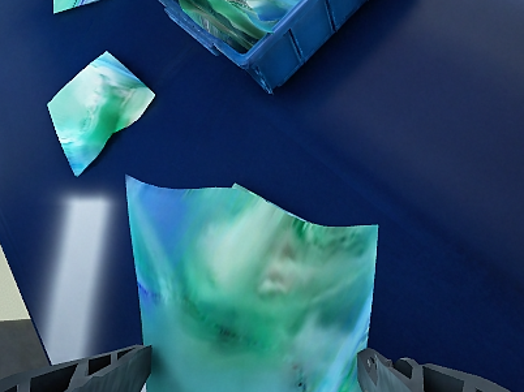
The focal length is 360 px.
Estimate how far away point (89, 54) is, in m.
0.284
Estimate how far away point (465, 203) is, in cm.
17.2
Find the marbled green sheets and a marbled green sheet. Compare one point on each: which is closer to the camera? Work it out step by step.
Marbled green sheets: at (266, 0), depth ~ 19.1 cm
Marbled green sheet: at (80, 111), depth ~ 25.0 cm
Depths: 19.1 < 25.0
Answer: marbled green sheets
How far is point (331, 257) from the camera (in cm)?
9.8
